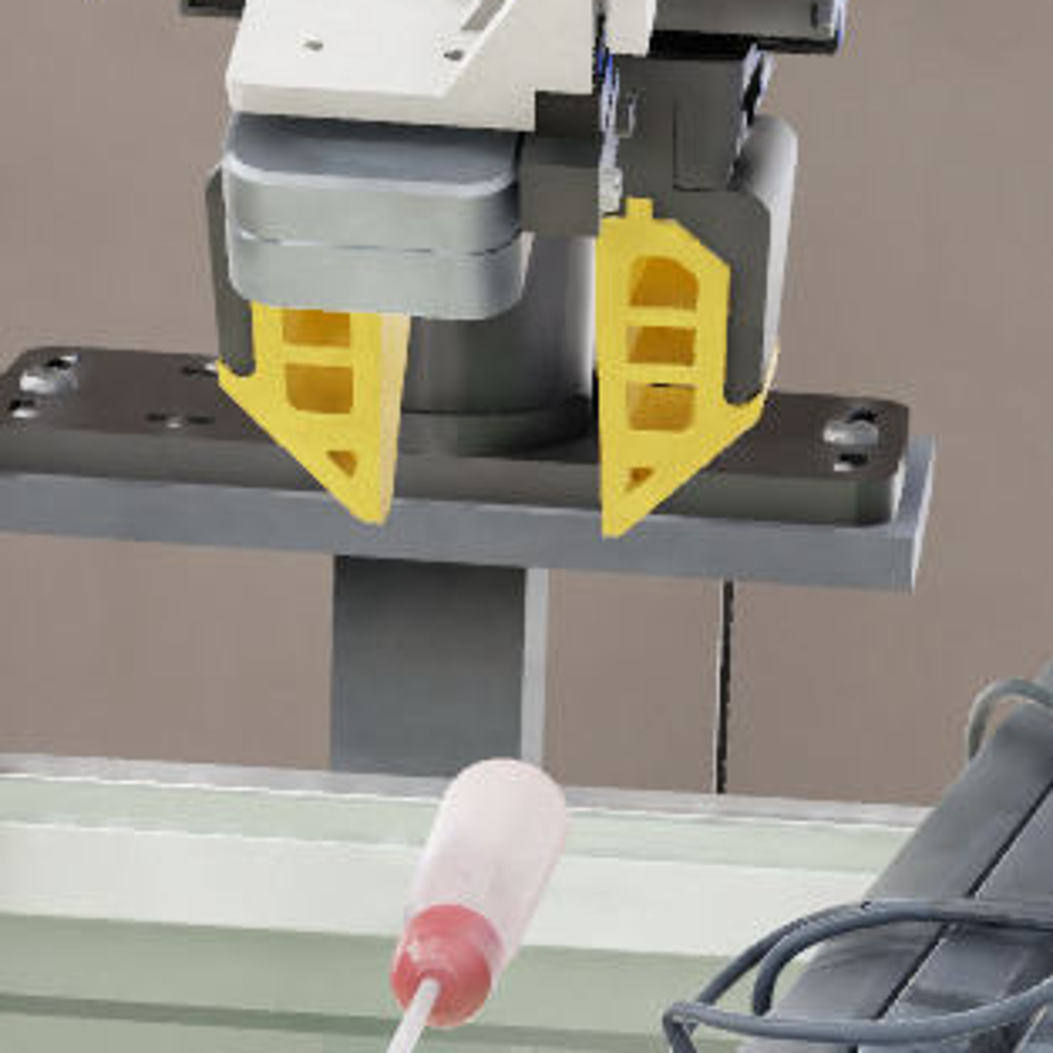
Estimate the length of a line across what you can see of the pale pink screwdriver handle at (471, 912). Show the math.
Real size: about 2.0 cm
Endpoints: (410, 888), (524, 934)
Apparent size = sqrt((524 - 410)^2 + (934 - 888)^2) = 123 px
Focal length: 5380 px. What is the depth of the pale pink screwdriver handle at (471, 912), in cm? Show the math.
Depth = focal length * real size / apparent size = 5380 * 2.0 / 123 = 87.5 cm
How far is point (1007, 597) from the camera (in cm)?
256.6
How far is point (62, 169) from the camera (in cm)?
254.2
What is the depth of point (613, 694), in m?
2.591
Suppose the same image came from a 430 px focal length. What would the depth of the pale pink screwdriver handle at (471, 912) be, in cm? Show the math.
Depth = focal length * real size / apparent size = 430 * 2.0 / 123 = 7.0 cm
